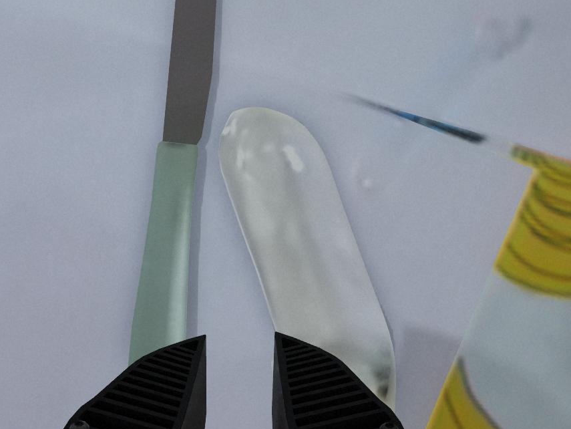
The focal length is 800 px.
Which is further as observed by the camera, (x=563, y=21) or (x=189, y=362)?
(x=563, y=21)

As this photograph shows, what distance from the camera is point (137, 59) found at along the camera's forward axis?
0.281m

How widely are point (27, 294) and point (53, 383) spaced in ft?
0.118

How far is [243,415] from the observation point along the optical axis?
310 millimetres

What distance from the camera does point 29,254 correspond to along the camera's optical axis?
29.1 centimetres

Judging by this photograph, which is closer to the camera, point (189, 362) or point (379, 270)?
point (189, 362)

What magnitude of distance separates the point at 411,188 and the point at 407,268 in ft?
0.101

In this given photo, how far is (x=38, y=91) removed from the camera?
0.919ft

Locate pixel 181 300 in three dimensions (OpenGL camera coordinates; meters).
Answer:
(-0.038, -0.031, -0.289)

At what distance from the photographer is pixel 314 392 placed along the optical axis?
17.4 cm

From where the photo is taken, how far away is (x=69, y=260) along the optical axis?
29.3 centimetres

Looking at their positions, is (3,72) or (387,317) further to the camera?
(387,317)

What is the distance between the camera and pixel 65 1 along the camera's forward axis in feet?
0.902

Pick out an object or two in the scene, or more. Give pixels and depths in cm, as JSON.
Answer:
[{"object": "knife", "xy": [166, 324], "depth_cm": 28.9}]

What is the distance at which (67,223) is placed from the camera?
290 millimetres

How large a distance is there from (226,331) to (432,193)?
0.093 m

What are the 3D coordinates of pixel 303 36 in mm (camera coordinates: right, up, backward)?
(6, 63, -285)

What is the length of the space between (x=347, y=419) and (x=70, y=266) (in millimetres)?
159
